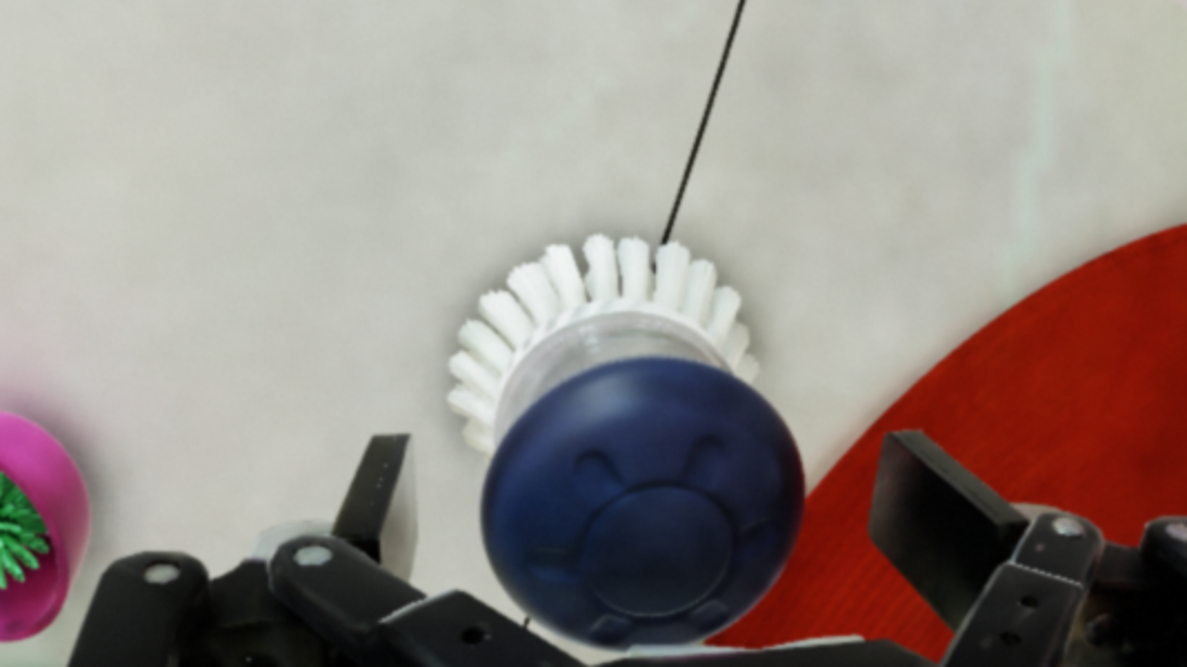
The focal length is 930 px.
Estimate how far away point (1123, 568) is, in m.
0.109
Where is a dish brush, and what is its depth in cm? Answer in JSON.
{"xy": [601, 516], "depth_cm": 14.6}
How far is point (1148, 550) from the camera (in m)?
0.107
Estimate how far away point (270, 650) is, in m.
0.108
